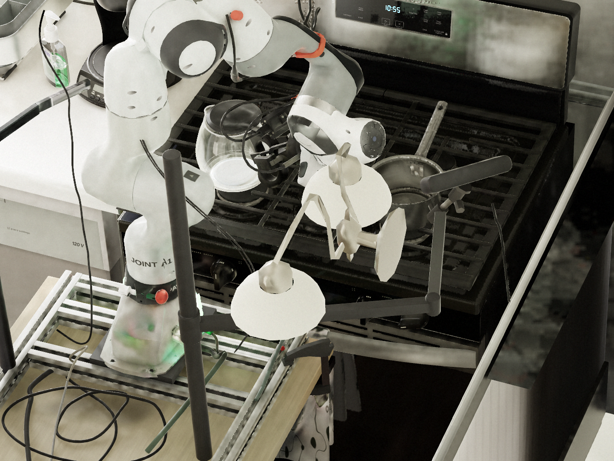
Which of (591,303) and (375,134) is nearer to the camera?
(375,134)

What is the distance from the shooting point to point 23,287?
15.530 feet

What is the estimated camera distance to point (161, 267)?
399.0cm

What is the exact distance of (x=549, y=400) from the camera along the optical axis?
4601mm

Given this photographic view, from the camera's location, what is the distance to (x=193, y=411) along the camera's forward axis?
384.7 centimetres

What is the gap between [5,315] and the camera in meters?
3.997

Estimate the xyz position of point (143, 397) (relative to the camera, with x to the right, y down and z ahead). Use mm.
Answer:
(-304, 310, 4056)

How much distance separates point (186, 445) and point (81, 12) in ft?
4.417

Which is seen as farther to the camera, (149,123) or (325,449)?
(325,449)

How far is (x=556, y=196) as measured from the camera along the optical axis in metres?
4.565

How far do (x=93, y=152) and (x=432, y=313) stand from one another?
0.687 m

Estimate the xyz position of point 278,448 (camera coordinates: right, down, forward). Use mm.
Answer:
(-51, 394, 3965)

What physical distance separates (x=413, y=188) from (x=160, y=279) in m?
0.603

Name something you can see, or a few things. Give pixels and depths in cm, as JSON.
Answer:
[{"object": "stove grate", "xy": [516, 193], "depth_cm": 432.1}]

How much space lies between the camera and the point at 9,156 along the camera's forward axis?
4.542 meters

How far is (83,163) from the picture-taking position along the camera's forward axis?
3.937 metres

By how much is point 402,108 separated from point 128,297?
0.821 m

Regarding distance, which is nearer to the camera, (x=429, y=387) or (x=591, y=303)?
(x=429, y=387)
